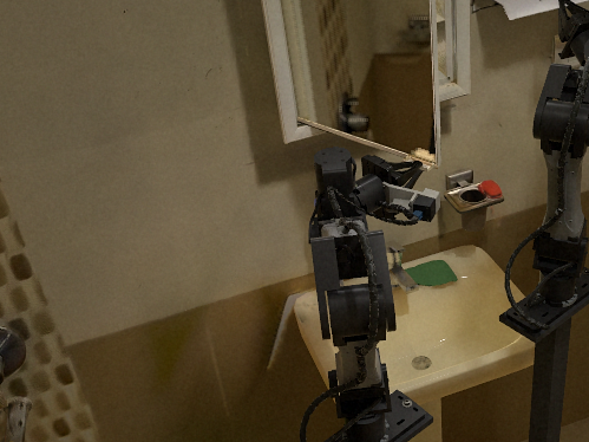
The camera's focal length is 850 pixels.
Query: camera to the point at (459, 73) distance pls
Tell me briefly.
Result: Looks like 1.64 metres.
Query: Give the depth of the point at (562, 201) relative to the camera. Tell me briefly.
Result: Depth: 1.36 metres.
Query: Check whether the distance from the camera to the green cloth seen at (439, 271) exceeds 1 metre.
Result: yes
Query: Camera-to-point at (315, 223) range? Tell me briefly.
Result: Depth: 1.28 metres.
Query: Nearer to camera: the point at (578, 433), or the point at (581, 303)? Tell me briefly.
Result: Pretty sure it's the point at (581, 303).
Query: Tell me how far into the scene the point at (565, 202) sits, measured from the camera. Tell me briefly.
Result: That's 1.37 metres.
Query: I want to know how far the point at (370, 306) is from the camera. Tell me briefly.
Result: The point at (370, 306) sits about 0.97 metres away.
